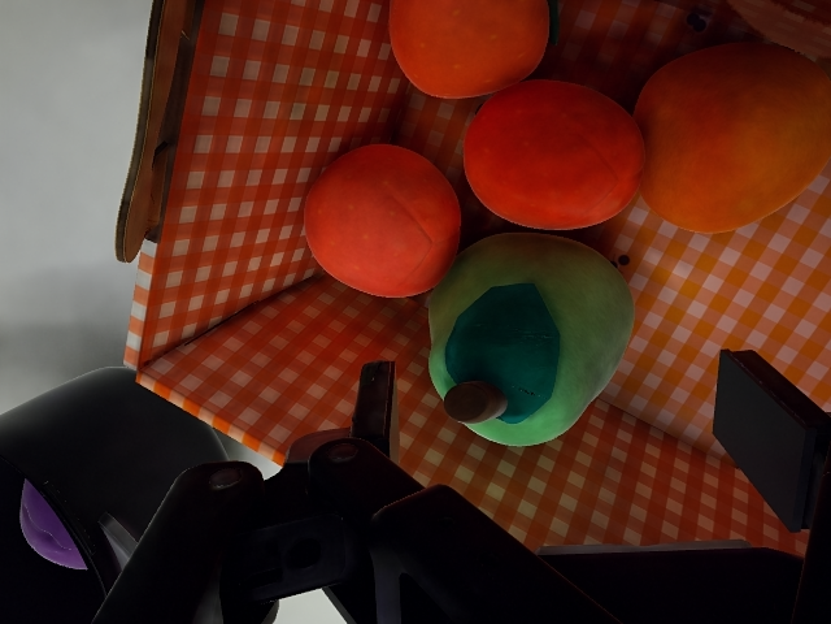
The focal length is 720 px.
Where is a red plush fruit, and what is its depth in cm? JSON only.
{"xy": [525, 156], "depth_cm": 19.6}
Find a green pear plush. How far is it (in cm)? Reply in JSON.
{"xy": [520, 304], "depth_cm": 19.8}
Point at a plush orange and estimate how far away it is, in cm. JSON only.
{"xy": [743, 117], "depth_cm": 17.7}
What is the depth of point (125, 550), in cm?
26.5
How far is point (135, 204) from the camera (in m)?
0.165
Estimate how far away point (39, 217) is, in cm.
34.5
